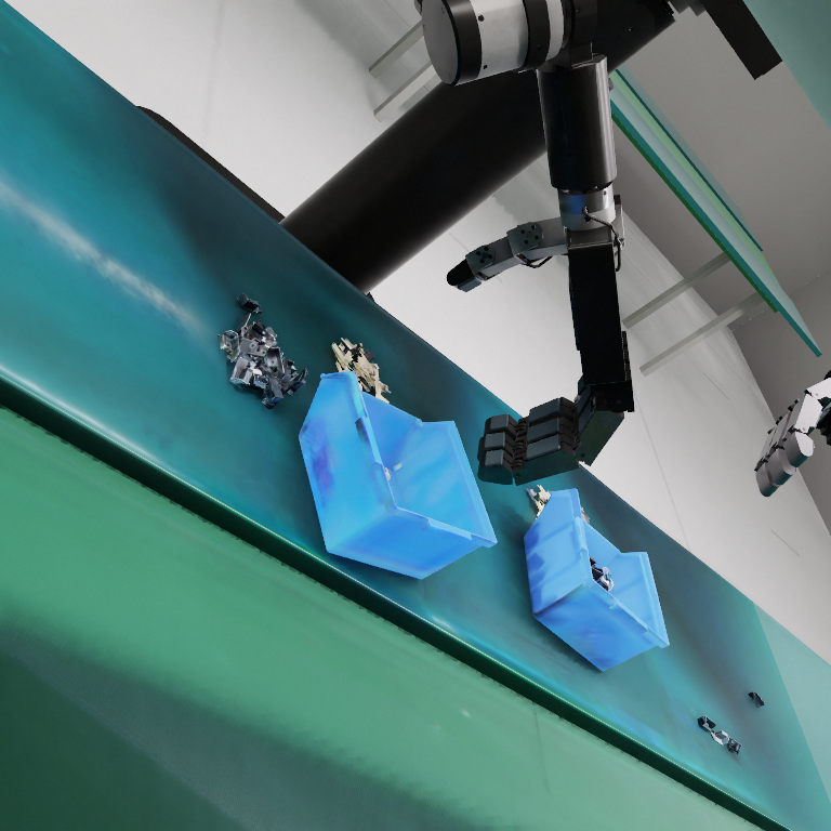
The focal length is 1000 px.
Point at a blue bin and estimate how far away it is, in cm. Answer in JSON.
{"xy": [380, 513], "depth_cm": 66.3}
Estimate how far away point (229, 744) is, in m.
0.547
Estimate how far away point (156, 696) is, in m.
0.526
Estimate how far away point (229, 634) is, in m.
0.594
